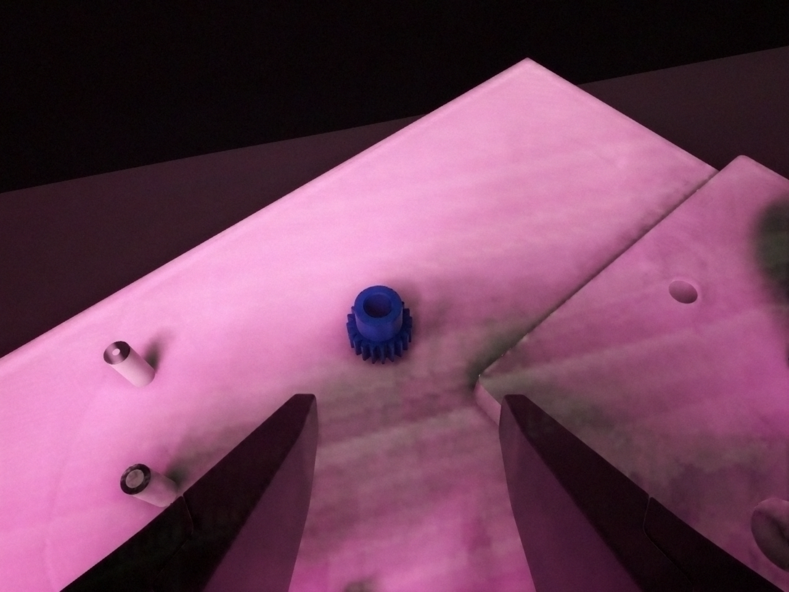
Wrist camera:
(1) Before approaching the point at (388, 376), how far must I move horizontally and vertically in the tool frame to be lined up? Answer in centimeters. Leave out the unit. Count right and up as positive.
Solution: -0.5, -2.7
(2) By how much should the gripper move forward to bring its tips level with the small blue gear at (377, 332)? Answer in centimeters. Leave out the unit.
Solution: 5.3
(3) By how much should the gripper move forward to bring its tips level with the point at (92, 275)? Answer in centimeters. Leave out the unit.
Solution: 9.8
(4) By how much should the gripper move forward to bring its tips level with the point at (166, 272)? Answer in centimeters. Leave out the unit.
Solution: 9.1
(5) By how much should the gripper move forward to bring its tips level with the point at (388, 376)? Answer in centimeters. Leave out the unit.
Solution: 5.6
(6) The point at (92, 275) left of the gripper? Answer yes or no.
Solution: Yes.
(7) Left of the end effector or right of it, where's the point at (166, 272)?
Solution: left
